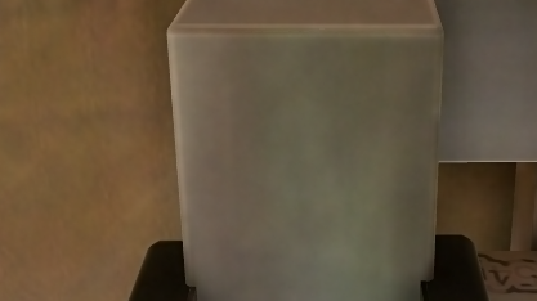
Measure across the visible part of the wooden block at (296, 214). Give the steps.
True size ≈ 2.4 cm
Edges: (180, 214), (436, 214)
Size in the image = 436 - 180 = 256 px
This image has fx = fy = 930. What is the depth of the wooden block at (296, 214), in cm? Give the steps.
Depth = focal length * true size / size in the image = 930 * 2.4 / 256 = 8.7 cm
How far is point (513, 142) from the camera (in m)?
0.117
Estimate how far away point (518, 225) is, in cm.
14.9
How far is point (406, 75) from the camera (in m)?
0.082
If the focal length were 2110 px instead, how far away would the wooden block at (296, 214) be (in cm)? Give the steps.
Depth = focal length * true size / size in the image = 2110 * 2.4 / 256 = 19.8 cm
